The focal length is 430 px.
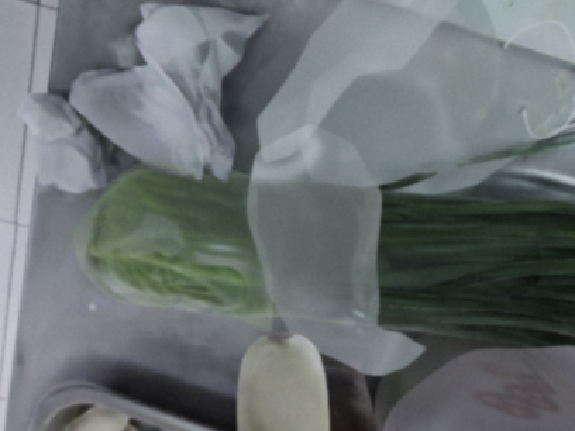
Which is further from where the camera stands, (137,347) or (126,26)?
(137,347)

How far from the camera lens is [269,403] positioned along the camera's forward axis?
0.374 feet

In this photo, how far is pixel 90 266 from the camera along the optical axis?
26.7 cm

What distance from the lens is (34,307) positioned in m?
0.330

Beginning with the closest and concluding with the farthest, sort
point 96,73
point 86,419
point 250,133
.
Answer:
point 96,73 → point 250,133 → point 86,419

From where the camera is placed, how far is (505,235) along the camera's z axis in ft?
0.828

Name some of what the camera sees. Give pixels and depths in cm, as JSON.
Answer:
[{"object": "crumpled white paper", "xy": [171, 127], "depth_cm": 24.5}]

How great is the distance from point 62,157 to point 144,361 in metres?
0.170

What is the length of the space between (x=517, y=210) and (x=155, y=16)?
9.22 inches

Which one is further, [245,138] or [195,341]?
[195,341]

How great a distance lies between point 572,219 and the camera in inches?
10.66

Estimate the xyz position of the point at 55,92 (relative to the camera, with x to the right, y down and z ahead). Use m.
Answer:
(-0.155, -0.082, 0.289)

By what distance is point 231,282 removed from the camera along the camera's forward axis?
244 mm

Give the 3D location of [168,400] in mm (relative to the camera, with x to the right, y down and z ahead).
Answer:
(-96, 150, 350)

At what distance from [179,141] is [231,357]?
18.1 cm

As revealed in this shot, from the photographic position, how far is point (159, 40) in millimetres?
219

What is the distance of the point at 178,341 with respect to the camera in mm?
336

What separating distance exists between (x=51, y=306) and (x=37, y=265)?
0.110 feet
